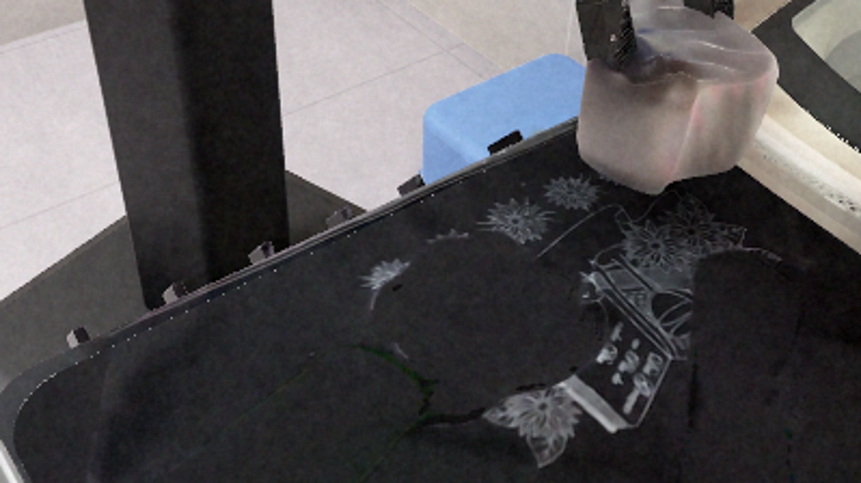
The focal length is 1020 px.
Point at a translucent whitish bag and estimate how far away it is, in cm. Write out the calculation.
Location: (726, 87)
Edge pixels: (635, 189), (705, 15)
Size in the image = sqrt((705 - 635)**2 + (189 - 15)**2) = 188 px
Real size ~ 13.3 cm
Distance from the camera = focal length * real size / size in the image = 1020 * 13.3 / 188 = 72.2 cm
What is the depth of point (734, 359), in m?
0.66
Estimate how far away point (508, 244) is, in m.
0.72
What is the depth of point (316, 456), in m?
0.57
